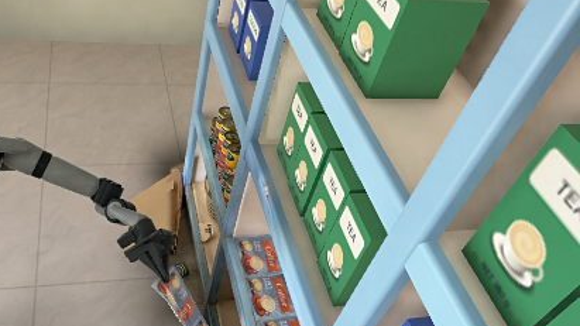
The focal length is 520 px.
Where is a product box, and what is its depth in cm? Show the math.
Pixel: (401, 27)
Edge pixels: (353, 11), (464, 51)
Apparent size = √((464 − 353)² + (51 − 11)²) = 118 px
True size ≈ 18.0 cm
Depth = focal length × true size ÷ apparent size = 520 × 18.0 ÷ 118 = 79.3 cm
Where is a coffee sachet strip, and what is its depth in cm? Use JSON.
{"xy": [188, 309], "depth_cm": 114.8}
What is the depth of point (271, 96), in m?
1.158
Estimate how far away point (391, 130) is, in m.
0.773
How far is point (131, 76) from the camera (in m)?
2.849
